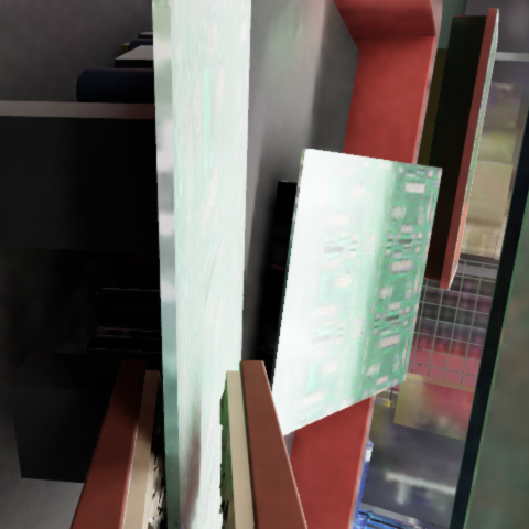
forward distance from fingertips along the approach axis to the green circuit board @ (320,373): 19.1 cm
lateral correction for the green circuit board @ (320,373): right
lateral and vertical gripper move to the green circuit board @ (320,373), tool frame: 5.9 cm right / 11.6 cm down
